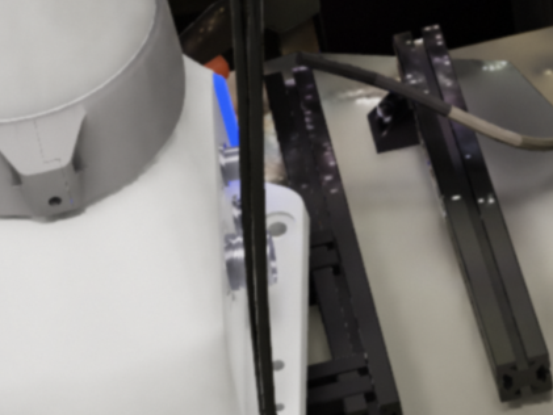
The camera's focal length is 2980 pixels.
the spot at 428,91 depth: 1.3 m
the spot at 423,152 depth: 1.3 m
the spot at 204,25 depth: 1.4 m
the spot at 181,385 depth: 1.1 m
the spot at 350,15 depth: 2.5 m
